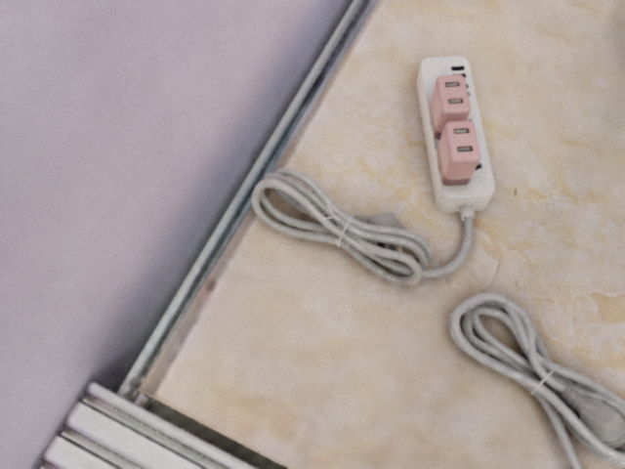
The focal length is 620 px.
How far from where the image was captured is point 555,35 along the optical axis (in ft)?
2.210

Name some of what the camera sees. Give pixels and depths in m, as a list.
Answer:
- pink plug (450, 150): 0.527 m

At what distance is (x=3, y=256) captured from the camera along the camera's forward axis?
359 millimetres

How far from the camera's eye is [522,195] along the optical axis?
594 millimetres

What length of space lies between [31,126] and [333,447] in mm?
330

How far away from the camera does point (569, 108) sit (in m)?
0.634

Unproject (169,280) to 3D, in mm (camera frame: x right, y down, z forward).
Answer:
(-140, 46, 610)

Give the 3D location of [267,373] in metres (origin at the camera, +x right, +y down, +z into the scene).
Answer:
(-0.039, 0.118, 0.527)

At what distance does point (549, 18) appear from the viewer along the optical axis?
0.684 metres

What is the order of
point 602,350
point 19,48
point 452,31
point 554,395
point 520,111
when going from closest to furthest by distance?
point 19,48 < point 554,395 < point 602,350 < point 520,111 < point 452,31

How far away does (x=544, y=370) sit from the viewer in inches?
19.77

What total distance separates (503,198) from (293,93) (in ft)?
0.918

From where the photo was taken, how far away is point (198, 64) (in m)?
0.484

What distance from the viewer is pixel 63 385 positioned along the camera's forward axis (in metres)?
0.493

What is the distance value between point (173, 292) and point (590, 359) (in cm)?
39.5

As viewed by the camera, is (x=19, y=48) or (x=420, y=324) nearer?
(x=19, y=48)

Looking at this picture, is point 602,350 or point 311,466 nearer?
point 311,466

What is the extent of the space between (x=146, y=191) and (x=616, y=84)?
489 millimetres
